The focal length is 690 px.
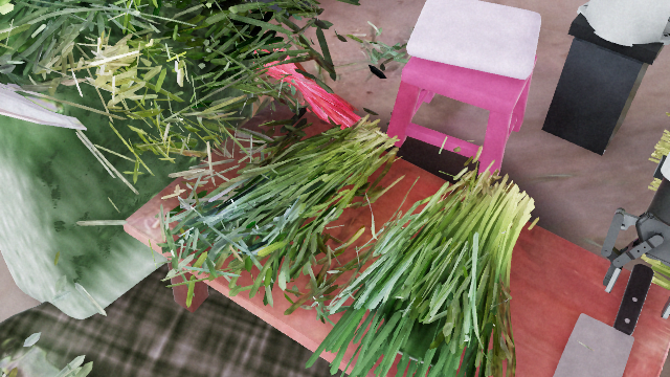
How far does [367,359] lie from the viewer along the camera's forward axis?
77.1 cm

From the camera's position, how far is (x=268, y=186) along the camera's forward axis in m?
0.956

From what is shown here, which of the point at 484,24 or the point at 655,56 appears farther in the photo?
the point at 484,24

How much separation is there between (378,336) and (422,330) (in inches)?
2.06

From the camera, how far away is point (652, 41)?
4.328 ft

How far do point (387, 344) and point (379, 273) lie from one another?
87 mm

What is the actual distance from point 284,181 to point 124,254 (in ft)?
0.894

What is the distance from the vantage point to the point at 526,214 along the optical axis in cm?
94.3

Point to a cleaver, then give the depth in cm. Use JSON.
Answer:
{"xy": [611, 352], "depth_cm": 84.3}

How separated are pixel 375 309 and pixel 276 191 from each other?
22.8 centimetres

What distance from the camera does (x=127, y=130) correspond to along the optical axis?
2.905 feet

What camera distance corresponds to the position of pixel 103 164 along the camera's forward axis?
2.813 feet

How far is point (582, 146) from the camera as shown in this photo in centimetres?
149.5

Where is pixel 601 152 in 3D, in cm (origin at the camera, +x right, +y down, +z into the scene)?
(57.4, -7.8, 147.7)

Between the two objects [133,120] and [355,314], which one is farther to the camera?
[133,120]

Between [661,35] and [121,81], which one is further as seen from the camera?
[661,35]

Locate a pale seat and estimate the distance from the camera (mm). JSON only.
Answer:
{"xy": [481, 34], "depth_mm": 1371}

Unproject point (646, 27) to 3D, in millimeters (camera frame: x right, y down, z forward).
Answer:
(589, -304, 1298)

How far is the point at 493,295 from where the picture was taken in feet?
2.700
